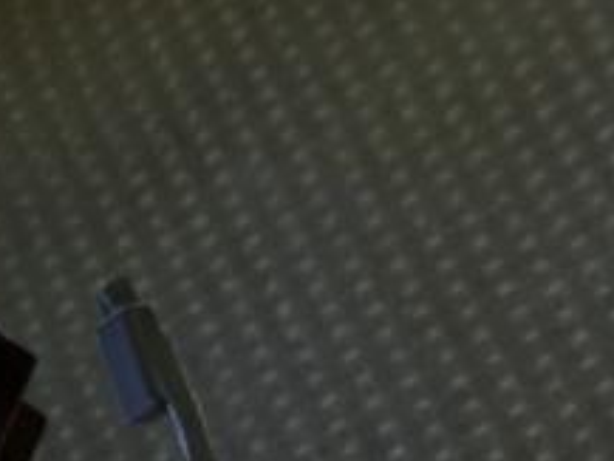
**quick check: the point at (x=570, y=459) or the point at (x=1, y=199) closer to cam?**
The point at (x=570, y=459).

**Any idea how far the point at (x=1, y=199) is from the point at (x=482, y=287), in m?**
About 0.39 m.

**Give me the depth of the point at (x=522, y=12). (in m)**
About 2.24 m.

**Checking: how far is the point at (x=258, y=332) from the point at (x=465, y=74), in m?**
About 0.21 m.

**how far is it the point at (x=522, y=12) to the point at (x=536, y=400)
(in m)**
About 0.29 m.

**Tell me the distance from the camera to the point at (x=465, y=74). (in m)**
About 2.24 m.

